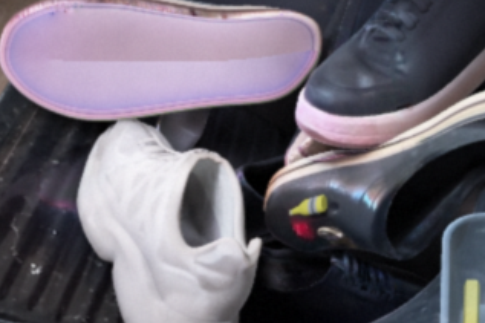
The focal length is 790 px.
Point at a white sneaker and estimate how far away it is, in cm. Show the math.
Location: (155, 236)
Endpoints: (103, 260), (242, 207)
Size in pixels = sqrt((242 - 103)^2 + (260 - 207)^2) = 149 px
Physical size ≈ 12.1 cm
Distance = focal length * physical size / size in pixels = 790 * 12.1 / 149 = 64.2 cm
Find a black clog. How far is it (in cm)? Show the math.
Location: (424, 159)
Endpoints: (393, 139), (431, 241)
Size in pixels = sqrt((431 - 393)^2 + (241 - 139)^2) = 109 px
Physical size ≈ 8.2 cm
Distance = focal length * physical size / size in pixels = 790 * 8.2 / 109 = 59.4 cm
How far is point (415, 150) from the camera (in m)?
0.567
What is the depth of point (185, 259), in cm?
56.2
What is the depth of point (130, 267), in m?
0.608
